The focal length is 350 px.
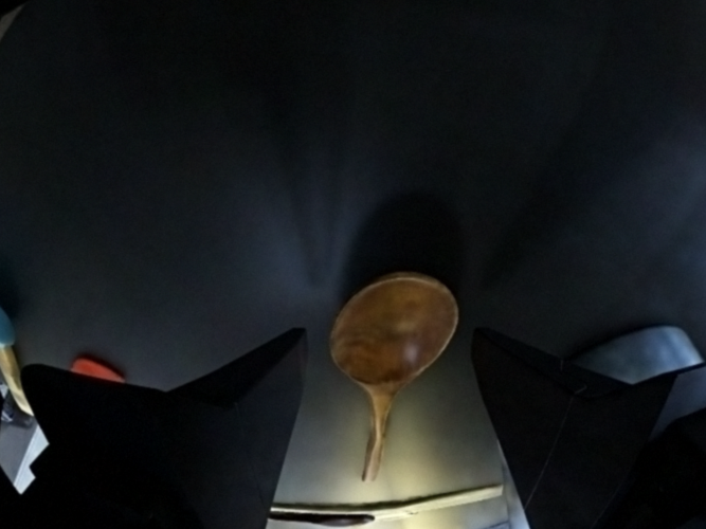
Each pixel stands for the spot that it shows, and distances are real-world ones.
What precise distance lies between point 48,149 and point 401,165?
0.11 m

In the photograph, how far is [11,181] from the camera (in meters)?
0.09

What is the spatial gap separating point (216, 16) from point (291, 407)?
98mm

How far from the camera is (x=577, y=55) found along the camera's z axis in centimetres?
6.3

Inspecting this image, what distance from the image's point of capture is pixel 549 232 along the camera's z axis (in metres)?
0.10

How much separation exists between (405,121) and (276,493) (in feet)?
1.21

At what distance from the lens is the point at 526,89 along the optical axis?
0.233 ft

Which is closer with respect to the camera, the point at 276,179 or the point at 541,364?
the point at 541,364

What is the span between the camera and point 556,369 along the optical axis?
66mm

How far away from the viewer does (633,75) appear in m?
0.06

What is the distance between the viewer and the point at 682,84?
0.197 ft

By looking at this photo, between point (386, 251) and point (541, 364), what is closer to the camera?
point (541, 364)

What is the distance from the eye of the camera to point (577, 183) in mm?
85

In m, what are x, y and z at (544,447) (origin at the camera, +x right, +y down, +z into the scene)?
(0.041, 0.039, 0.061)

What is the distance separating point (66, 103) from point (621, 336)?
0.23 metres

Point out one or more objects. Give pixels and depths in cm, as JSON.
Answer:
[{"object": "small brown wooden spoon", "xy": [372, 346], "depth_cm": 12.4}, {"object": "light wooden spatula", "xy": [446, 500], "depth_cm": 29.2}, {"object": "dark brown wooden spoon", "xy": [330, 522], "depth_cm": 32.9}]

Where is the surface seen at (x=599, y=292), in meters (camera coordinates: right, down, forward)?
(0.094, 0.011, 0.112)

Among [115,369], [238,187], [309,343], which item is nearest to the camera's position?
[238,187]
